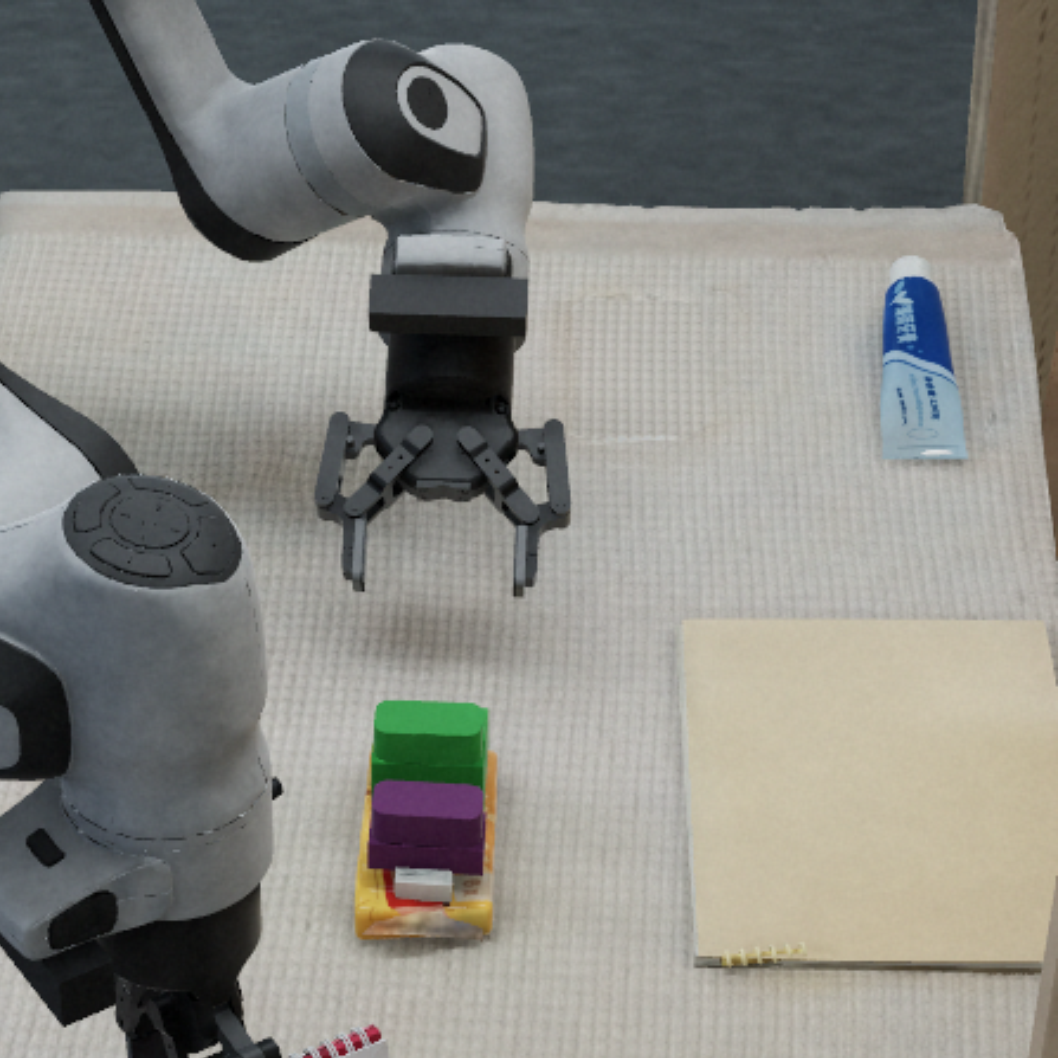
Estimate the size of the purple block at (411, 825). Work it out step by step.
Actual span ≈ 6.2 cm
Edge pixels: (369, 823), (484, 830)
Span in the image = √((484 - 369)² + (830 - 823)²) = 115 px
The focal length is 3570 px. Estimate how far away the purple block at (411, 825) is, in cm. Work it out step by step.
Depth = focal length · actual span / span in the image = 3570 · 6.2 / 115 = 192.5 cm
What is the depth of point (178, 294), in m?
2.454
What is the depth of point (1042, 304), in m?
2.795
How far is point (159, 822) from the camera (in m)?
1.450
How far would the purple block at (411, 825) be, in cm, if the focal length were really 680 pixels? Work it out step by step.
Depth = focal length · actual span / span in the image = 680 · 6.2 / 115 = 36.7 cm
